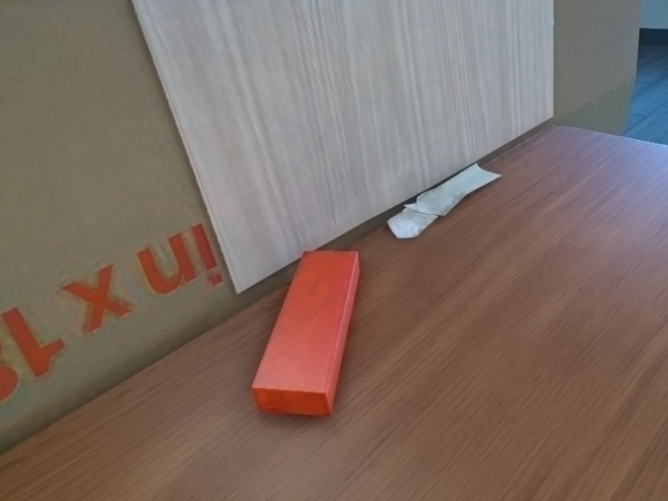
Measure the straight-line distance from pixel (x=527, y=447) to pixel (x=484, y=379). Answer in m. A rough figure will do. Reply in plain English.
The 3D distance between pixel (x=527, y=447) and pixel (x=484, y=379) comes to 0.03m.
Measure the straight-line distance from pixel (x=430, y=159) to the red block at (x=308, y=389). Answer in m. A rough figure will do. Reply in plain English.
The 3D distance between pixel (x=430, y=159) and the red block at (x=308, y=389) comes to 0.18m.
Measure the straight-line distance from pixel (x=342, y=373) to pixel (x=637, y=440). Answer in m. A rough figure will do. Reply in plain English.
The 3D distance between pixel (x=342, y=373) and pixel (x=637, y=440) comes to 0.10m.
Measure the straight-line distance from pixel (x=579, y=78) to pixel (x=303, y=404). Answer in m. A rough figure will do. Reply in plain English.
The 3D distance between pixel (x=579, y=78) and pixel (x=303, y=404) comes to 0.37m.
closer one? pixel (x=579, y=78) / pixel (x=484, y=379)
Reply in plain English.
For pixel (x=579, y=78) versus pixel (x=484, y=379), closer to the camera is pixel (x=484, y=379).
